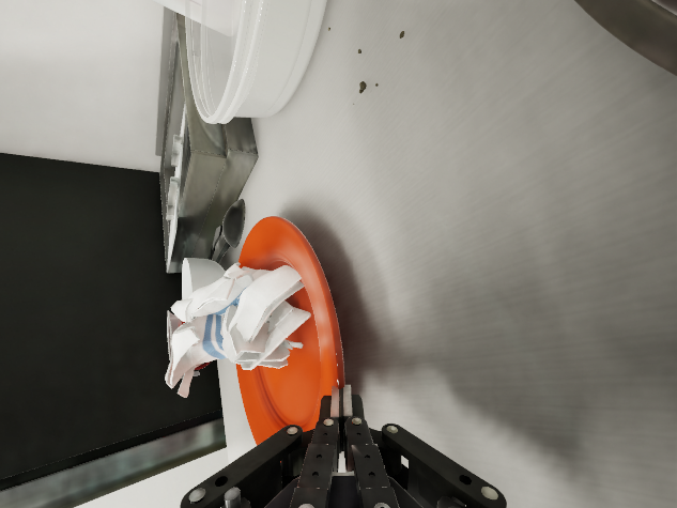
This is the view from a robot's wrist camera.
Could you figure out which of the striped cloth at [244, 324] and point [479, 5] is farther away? striped cloth at [244, 324]
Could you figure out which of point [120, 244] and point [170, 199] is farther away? point [120, 244]
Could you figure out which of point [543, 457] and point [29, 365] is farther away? point [29, 365]
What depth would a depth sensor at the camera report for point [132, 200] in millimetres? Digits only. 745
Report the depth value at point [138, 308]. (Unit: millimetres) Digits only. 662
